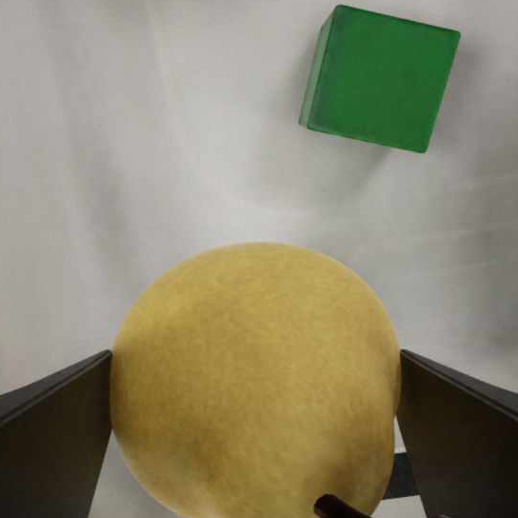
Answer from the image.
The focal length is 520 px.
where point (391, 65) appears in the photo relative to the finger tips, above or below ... above
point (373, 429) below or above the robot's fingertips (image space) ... below
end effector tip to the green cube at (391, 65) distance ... 10 centimeters
